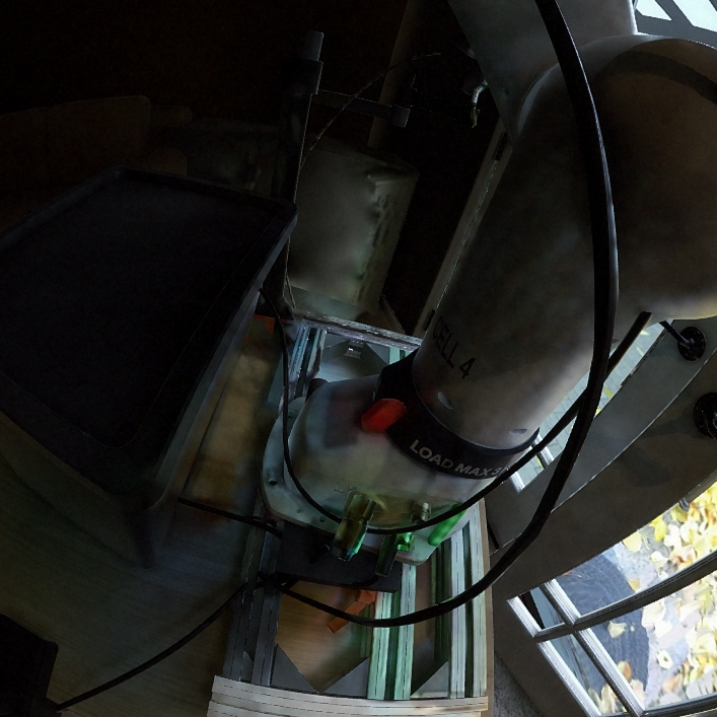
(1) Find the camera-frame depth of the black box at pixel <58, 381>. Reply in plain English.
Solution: The distance between the camera and the black box at pixel <58, 381> comes out to 17.3cm.
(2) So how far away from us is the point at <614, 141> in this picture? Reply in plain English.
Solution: The estimated depth of the point at <614, 141> from the camera is 7.1cm.
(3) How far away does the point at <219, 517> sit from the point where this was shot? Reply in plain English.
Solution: The depth of the point at <219, 517> is 33.5cm.
